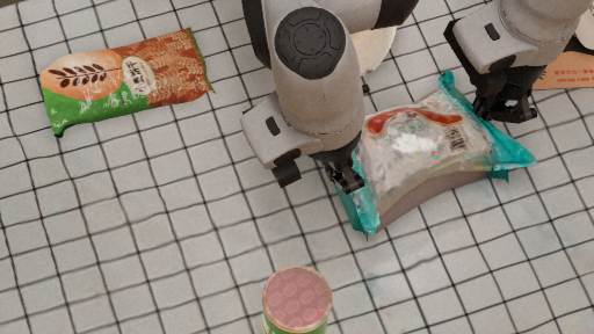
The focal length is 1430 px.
1. What depth does the camera see the spot at [480, 74] at?
1.56 meters
2. Give the depth of the spot at [197, 49] relative to the camera.
1.78 meters
3. What depth would a depth sensor at the camera report for the spot at [104, 82]?
1.73 meters
4. How far do you reckon the spot at [197, 49] is from the spot at [480, 74]?
0.40 meters
5. Depth of the spot at [505, 41] from the viewer?
1.54 meters
6. what depth is the spot at [494, 65] at
1.54 meters
